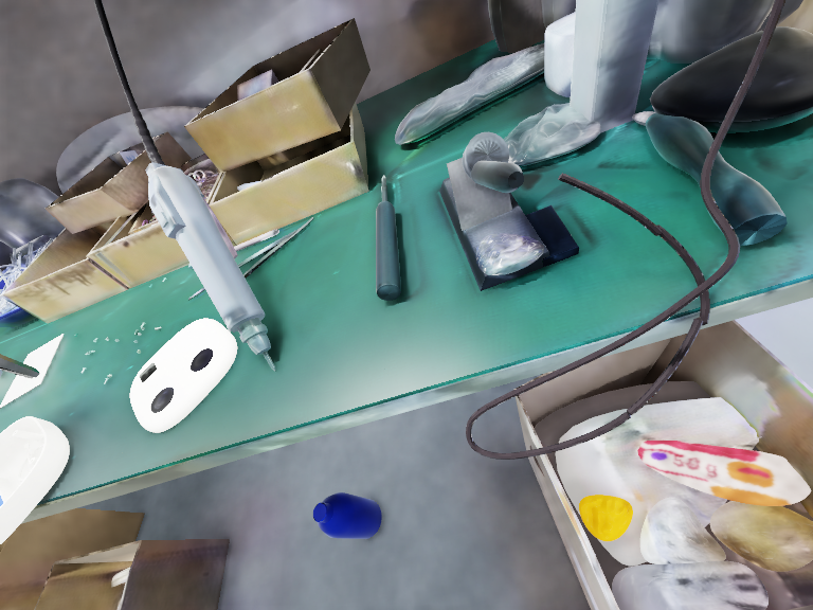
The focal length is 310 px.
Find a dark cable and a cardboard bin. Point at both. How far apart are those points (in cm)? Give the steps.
Dark cable: at (709, 200), depth ≈ 17.8 cm
Cardboard bin: at (315, 87), depth ≈ 36.2 cm
Difference across the image ≈ 34.4 cm
Depth difference = 36.2 - 17.8 = 18.4 cm
Straight-line distance = √(difference across the image² + depth difference²) = √(34.4² + 18.4²) = 39.0 cm
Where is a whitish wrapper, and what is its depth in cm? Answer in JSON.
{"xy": [661, 531], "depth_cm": 40.3}
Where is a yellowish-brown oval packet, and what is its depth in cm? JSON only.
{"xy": [751, 527], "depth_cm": 38.4}
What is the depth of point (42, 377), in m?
0.402
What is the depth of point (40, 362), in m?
0.428
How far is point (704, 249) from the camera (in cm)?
21.1
